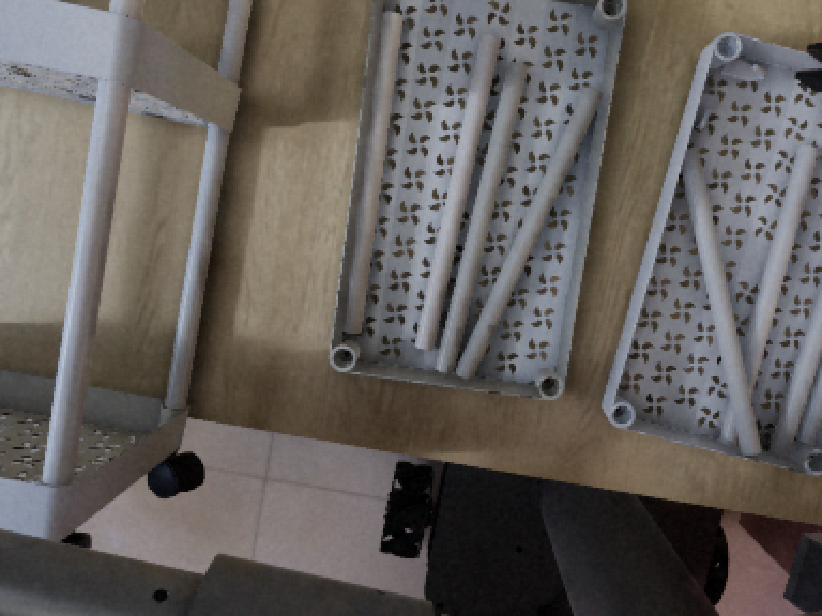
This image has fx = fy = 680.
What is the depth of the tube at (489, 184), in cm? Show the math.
True size ≈ 26.3 cm
Opposite edges: (444, 371), (519, 62)
Size in pixels = √((519 − 444)² + (371 − 62)²) = 318 px
Depth = focal length × true size ÷ size in pixels = 680 × 26.3 ÷ 318 = 56.2 cm
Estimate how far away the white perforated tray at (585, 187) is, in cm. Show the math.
True size ≈ 20.2 cm
Opposite edges: (353, 171), (594, 201)
Size in pixels = √((594 − 353)² + (201 − 171)²) = 243 px
Depth = focal length × true size ÷ size in pixels = 680 × 20.2 ÷ 243 = 56.5 cm
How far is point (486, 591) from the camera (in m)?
1.187
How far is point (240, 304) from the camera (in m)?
0.587
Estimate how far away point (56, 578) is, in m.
0.253
